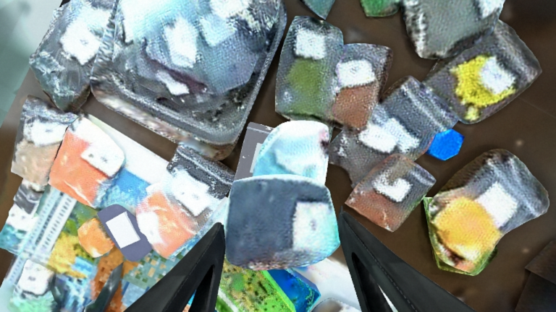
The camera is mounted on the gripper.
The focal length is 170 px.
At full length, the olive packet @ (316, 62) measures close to 8.4 cm.
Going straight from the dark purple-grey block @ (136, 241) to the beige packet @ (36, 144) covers 11.8 cm.
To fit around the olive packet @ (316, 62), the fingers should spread 5.1 cm.
